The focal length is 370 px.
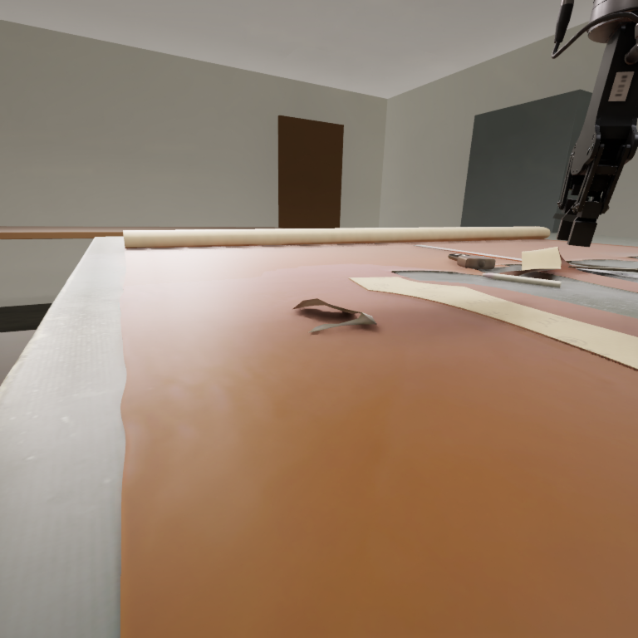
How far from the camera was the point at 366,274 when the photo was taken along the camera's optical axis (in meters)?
0.501

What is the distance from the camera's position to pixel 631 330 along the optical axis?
28.2 cm

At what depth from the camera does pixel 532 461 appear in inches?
5.05

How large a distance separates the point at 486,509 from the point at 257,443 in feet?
0.252

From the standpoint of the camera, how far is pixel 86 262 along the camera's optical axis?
0.555 metres

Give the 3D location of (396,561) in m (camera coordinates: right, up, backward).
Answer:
(0.019, -0.060, -0.090)

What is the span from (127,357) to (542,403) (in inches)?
8.43

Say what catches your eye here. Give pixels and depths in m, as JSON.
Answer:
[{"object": "white cylindrical stick", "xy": [489, 275], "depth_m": 0.495}, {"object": "curled scrap", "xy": [369, 320], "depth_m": 0.268}]

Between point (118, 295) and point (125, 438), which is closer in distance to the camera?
point (125, 438)

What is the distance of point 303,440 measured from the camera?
13.6 centimetres

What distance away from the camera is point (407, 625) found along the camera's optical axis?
0.076m

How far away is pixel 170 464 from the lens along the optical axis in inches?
4.80

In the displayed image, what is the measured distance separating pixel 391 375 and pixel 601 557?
4.31 inches

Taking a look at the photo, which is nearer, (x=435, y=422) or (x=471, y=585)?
(x=471, y=585)

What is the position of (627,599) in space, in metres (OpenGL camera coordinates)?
(0.069, -0.063, -0.083)

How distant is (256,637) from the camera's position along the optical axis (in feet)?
0.241

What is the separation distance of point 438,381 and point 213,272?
368 mm

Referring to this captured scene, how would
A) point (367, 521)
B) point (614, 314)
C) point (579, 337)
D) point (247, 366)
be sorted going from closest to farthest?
point (367, 521)
point (247, 366)
point (579, 337)
point (614, 314)
